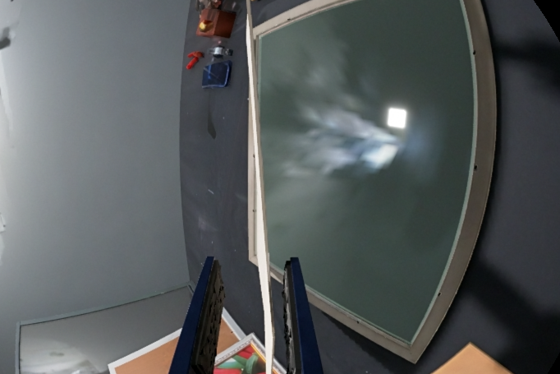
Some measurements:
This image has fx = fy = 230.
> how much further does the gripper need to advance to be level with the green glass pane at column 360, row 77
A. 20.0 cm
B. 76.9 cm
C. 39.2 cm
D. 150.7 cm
A
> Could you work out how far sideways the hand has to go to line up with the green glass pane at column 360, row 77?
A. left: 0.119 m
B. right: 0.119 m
B
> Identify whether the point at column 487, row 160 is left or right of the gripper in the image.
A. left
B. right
B
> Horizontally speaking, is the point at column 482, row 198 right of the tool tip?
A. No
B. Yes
B
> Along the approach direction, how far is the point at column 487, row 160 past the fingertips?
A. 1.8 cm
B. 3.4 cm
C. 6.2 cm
C
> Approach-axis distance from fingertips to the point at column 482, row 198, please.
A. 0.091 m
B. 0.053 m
B
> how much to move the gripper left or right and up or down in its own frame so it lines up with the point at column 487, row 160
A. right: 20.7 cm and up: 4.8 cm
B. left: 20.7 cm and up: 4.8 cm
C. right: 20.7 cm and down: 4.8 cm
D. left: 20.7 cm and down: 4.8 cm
A
